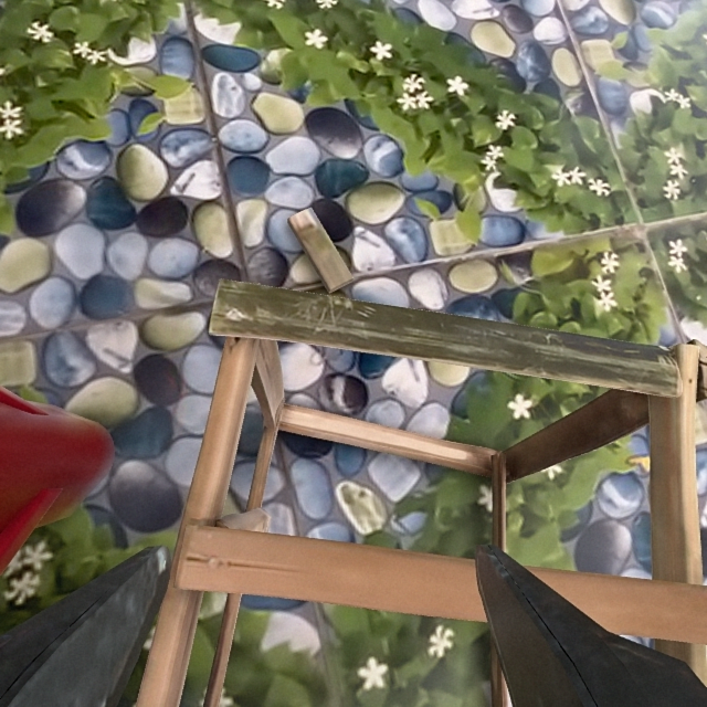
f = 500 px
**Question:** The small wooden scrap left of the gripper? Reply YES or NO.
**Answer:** YES

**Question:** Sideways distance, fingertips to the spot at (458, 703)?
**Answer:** right: 8.9 cm

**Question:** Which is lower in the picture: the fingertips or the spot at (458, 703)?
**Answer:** the spot at (458, 703)

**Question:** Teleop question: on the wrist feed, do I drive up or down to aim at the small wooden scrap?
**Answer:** up

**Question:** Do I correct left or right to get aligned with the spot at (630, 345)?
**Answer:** right

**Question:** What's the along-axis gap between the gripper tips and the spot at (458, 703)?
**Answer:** 26.9 cm

